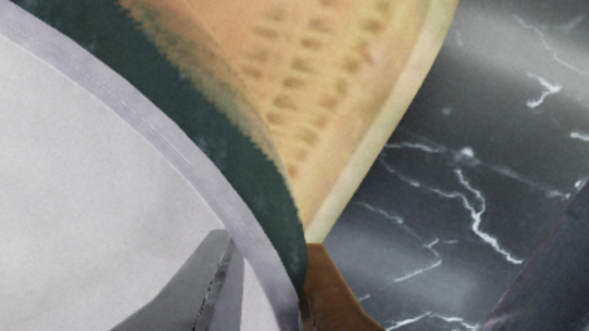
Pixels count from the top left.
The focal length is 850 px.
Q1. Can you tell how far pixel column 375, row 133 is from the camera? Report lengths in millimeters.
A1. approximately 236 millimeters

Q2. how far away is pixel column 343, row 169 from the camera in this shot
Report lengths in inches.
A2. approximately 9.6 inches

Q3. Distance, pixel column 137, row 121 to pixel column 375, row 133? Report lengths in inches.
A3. approximately 5.7 inches

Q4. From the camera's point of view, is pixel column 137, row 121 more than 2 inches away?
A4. yes

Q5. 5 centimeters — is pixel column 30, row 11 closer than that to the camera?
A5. no

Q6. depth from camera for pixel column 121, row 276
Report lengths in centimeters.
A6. approximately 20.3 centimeters

